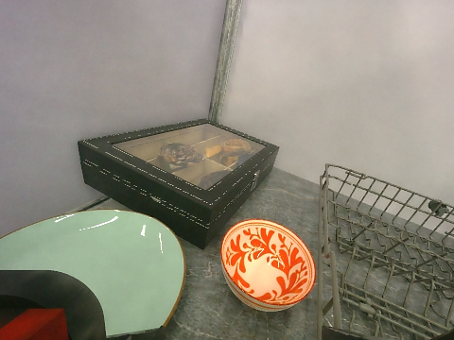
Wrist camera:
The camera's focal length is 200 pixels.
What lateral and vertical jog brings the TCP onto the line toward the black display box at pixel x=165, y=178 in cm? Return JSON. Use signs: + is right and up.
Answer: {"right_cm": -12.1, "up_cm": 4.9}
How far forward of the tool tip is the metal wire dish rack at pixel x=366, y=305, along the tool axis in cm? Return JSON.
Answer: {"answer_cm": 13.7}
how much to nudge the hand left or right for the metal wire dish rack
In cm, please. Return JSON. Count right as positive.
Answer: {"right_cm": 15.3}
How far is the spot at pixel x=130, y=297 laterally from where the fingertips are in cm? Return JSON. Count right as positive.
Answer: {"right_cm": -12.1}
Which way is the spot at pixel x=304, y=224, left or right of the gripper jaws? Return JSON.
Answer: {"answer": "right"}
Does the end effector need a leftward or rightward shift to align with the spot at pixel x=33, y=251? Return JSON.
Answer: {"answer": "left"}
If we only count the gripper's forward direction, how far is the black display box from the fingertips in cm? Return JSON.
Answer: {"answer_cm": 17.8}
